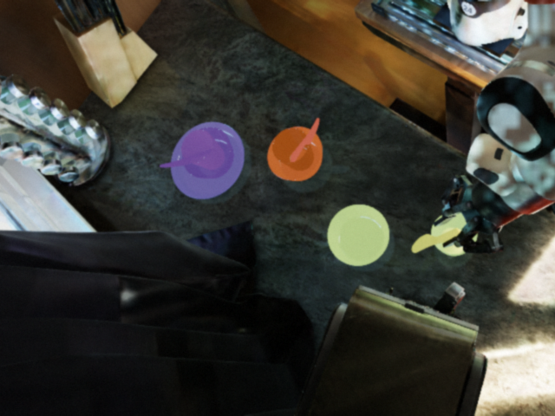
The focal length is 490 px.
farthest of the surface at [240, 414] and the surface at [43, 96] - The surface at [43, 96].
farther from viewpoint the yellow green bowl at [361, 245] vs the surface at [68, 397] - The yellow green bowl at [361, 245].
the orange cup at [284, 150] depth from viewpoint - 41.4 inches.
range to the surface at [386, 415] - 22.2 inches.
